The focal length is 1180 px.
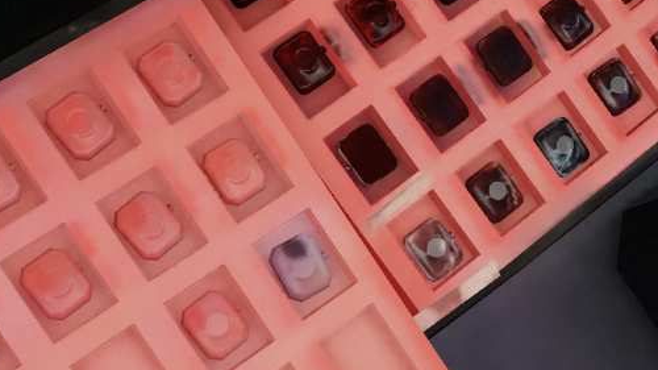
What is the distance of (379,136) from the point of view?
871 mm

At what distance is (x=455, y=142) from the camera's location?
888 millimetres

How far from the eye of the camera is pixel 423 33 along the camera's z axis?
89.9 cm

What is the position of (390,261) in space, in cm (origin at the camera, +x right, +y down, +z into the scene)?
(4.4, 5.5, 85.1)

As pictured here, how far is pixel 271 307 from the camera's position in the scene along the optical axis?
772mm

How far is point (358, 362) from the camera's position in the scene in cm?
79.3

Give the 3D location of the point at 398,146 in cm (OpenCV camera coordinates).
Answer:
(5.2, -2.8, 87.8)

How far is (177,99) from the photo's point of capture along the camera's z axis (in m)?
0.787

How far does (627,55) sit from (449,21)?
15.6 cm

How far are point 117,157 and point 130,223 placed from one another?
0.047 meters

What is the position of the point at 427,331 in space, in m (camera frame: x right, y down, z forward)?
(0.073, 0.109, 0.875)

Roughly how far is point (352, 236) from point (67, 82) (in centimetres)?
21.1

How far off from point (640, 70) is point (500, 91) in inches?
4.77

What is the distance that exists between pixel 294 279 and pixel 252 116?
113mm

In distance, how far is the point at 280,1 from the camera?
883 mm

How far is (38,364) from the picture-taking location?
72.7cm

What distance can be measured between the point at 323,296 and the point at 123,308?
0.135 metres

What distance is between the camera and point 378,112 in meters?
0.873
